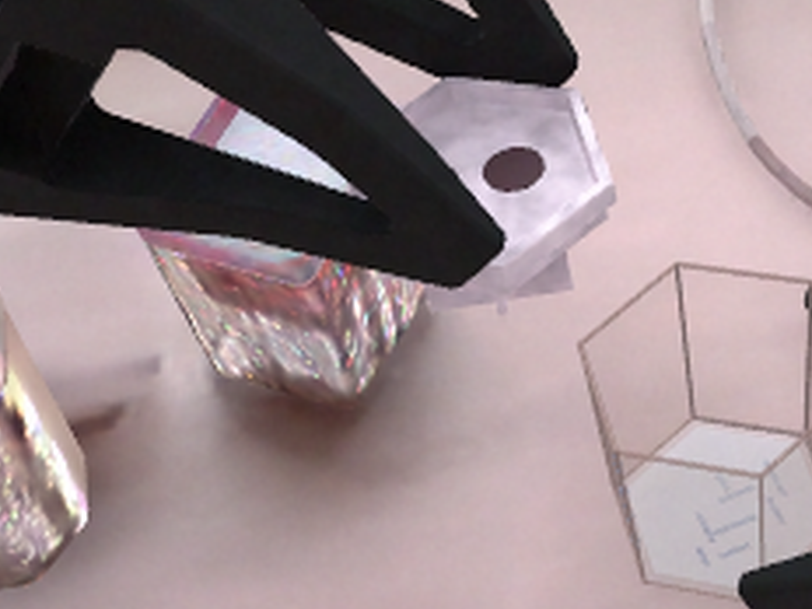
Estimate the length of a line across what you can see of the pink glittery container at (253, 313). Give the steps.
Physical size ≈ 4.6 cm
Opposite edges: (171, 293), (394, 348)
Apparent size = √((394 − 171)² + (348 − 293)²) = 230 px
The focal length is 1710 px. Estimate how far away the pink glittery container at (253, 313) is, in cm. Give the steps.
Distance = focal length × physical size / apparent size = 1710 × 4.6 / 230 = 34.2 cm
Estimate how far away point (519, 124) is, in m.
0.273
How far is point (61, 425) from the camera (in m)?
0.328
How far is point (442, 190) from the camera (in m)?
0.235
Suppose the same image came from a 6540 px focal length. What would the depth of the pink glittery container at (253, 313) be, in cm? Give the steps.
Distance = focal length × physical size / apparent size = 6540 × 4.6 / 230 = 130.8 cm
